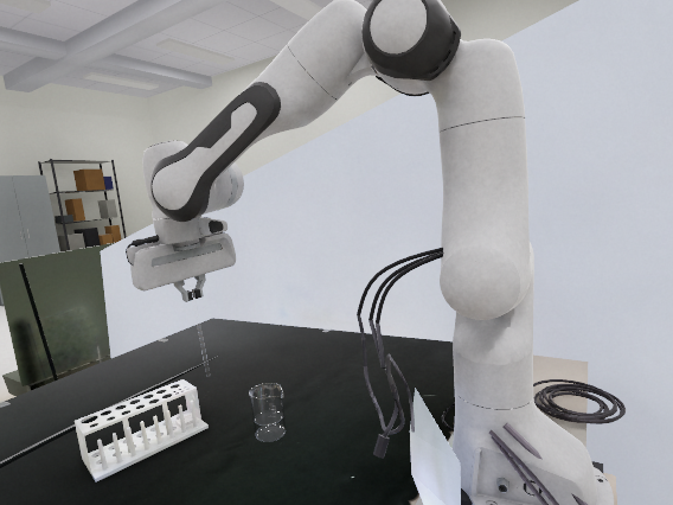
Is the white test tube rack located at (140, 448) or the spot at (533, 416) the nearer one?
For the white test tube rack located at (140, 448) versus the spot at (533, 416), closer to the camera is the spot at (533, 416).
Is the clear glass beaker located at (264, 421) or the spot at (418, 77) the nearer one?
For the clear glass beaker located at (264, 421) versus the spot at (418, 77), closer to the camera is the spot at (418, 77).
Is the spot at (55, 461) or the spot at (363, 75) the nearer one?
For the spot at (55, 461) versus the spot at (363, 75), closer to the camera is the spot at (363, 75).
Is the spot at (402, 448) or the spot at (313, 502) the nearer one?
For the spot at (402, 448) versus the spot at (313, 502), closer to the camera is the spot at (313, 502).
At what distance from the camera does the spot at (62, 480) appear, in mm?
The camera is separated from the spot at (62, 480) by 750 mm.
Give an estimate of the distance between the spot at (55, 461) and the white test tube rack located at (140, 448). [mm]
The spot at (55, 461) and the white test tube rack located at (140, 448) are 174 mm apart.
